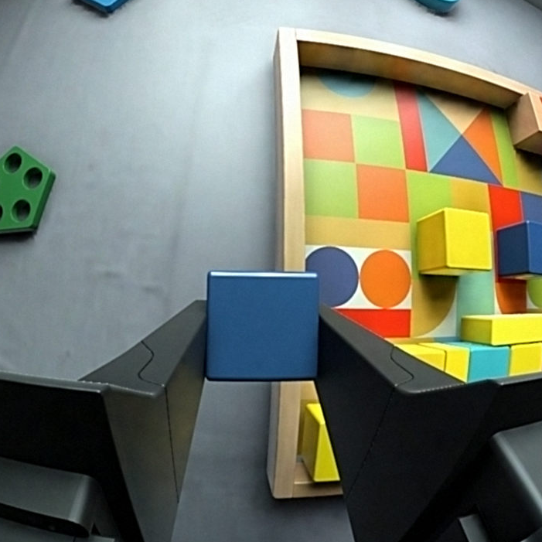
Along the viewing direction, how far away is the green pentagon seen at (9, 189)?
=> 0.160 metres
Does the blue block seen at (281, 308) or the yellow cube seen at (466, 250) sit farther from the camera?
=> The yellow cube
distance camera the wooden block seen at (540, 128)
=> 0.174 metres
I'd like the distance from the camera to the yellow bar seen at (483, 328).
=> 0.164 metres
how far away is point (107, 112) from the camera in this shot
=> 0.179 metres
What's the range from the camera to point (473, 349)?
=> 0.155 metres
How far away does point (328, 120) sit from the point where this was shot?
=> 0.186 metres
